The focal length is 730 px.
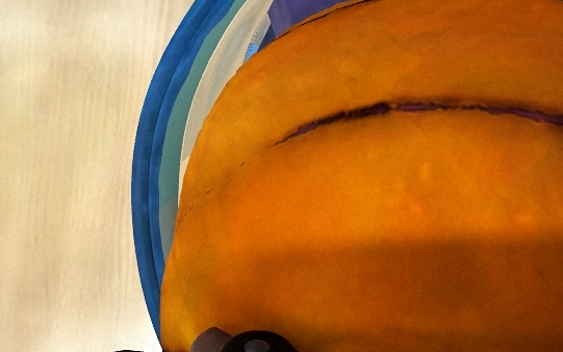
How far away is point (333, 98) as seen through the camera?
0.135 m

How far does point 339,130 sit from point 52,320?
0.453 meters

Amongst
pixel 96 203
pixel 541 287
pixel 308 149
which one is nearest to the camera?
pixel 541 287

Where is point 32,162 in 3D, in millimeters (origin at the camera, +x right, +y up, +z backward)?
(-169, 9, -497)

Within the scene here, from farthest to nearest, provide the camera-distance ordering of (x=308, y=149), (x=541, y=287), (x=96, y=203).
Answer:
(x=96, y=203) → (x=308, y=149) → (x=541, y=287)

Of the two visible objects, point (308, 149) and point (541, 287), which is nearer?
point (541, 287)

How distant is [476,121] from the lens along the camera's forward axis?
0.402 feet

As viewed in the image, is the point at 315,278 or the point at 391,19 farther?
the point at 391,19

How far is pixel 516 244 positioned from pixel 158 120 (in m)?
0.128

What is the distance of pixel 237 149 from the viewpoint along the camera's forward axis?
0.478 ft

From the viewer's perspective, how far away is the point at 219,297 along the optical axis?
5.12 inches

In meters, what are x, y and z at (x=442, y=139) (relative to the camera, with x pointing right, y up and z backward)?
(0.026, 0.006, -0.121)

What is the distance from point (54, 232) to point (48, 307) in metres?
0.059

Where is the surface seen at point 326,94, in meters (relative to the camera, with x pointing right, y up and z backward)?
(0.008, 0.015, -0.136)

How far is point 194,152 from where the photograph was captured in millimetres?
163

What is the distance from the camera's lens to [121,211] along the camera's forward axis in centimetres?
50.7

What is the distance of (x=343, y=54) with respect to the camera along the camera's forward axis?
5.60 inches

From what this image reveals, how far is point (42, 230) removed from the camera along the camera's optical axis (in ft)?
1.675

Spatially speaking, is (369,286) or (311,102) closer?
(369,286)

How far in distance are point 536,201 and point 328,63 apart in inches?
1.95

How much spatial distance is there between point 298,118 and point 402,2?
39 mm

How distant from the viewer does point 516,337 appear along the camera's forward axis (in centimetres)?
10.7
